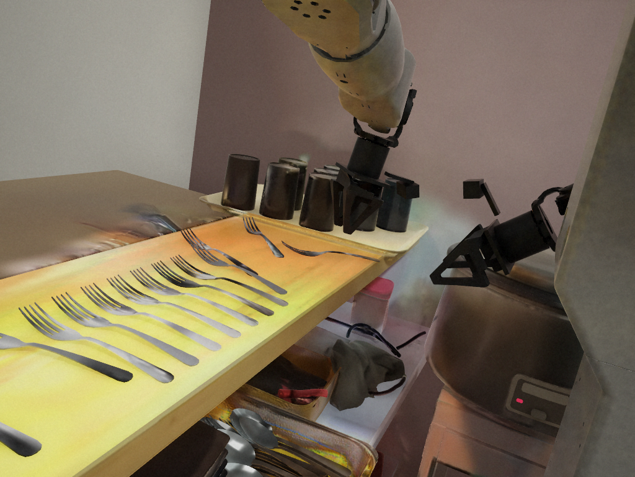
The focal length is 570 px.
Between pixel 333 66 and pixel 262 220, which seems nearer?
pixel 333 66

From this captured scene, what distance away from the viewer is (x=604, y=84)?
1.847 feet

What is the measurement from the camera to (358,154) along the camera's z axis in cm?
91.8

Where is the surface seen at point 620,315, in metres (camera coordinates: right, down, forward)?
(0.241, 0.062, 0.451)

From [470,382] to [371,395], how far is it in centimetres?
18.2

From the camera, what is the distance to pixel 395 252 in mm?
1007

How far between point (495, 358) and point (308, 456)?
0.328 meters

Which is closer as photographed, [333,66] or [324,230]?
[333,66]

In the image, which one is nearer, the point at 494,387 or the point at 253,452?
the point at 253,452

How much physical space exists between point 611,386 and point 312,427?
448 mm

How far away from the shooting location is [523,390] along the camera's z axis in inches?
33.83

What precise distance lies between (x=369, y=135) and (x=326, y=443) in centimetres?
47.0

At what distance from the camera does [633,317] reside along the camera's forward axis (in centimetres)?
44.8

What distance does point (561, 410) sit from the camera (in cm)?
84.4

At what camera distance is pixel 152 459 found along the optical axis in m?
0.538

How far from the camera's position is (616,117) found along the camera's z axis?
428 millimetres

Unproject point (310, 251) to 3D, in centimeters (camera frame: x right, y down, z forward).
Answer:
(-1.2, 2.2, 97.3)
